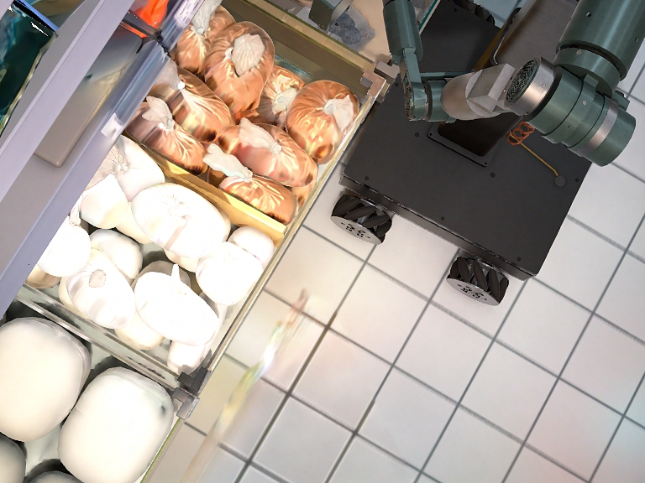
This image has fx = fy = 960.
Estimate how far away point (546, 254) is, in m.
2.437
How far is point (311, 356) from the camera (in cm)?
261.3
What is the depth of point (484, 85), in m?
1.273
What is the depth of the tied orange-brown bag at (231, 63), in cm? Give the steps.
Physical size ≈ 12.4 cm
Edge pixels: (208, 54), (268, 78)
Size in pixels = √((268 − 208)² + (78 − 54)²) = 65 px
Distance from the camera = focal length × physical size / size in pixels = 960 × 12.4 / 65 = 183.1 cm
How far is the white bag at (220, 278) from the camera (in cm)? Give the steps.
Physical size ≈ 11.0 cm
Edge pixels: (205, 294), (247, 252)
Size in pixels = √((247 − 205)² + (294 − 252)²) = 59 px
Distance from the camera = focal length × physical size / size in pixels = 960 × 11.0 / 59 = 179.0 cm
